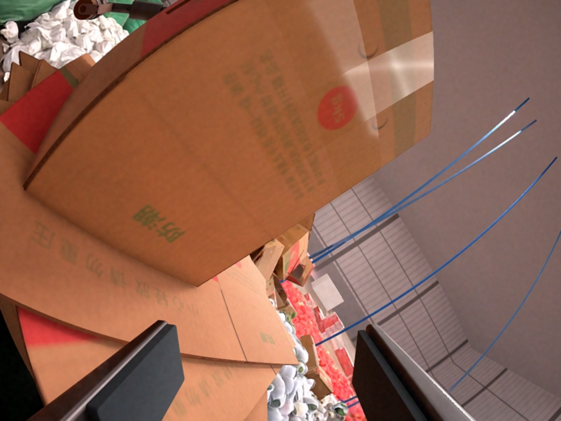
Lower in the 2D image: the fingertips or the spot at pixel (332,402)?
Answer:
the spot at pixel (332,402)
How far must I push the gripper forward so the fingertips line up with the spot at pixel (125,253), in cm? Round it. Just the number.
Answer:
11
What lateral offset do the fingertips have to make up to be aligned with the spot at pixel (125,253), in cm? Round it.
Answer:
left by 12
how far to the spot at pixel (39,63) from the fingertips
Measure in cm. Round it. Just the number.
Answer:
34
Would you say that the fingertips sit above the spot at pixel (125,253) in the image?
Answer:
no
